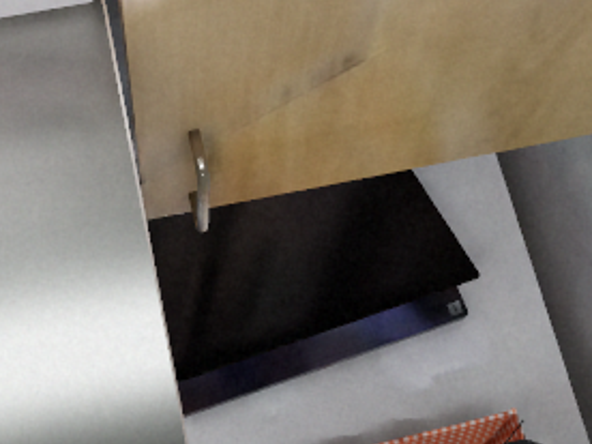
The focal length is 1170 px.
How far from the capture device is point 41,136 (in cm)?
58.1

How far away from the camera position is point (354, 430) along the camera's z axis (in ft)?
4.316

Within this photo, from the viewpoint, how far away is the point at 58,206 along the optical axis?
1.938ft

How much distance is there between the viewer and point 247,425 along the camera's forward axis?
1.307 meters

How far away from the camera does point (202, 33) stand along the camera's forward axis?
0.622 m

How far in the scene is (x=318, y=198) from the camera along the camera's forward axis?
1366 mm

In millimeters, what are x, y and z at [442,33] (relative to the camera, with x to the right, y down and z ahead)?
(86, -110, 690)

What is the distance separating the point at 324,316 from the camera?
1.253 meters

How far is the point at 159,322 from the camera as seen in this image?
0.615 m

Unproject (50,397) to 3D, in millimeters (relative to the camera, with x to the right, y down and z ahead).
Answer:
(-130, 93, 612)

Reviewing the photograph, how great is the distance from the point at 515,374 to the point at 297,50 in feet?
2.564

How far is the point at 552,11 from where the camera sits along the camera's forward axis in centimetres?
69.9

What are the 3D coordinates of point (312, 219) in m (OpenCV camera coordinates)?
(0.018, -0.002, 1.345)
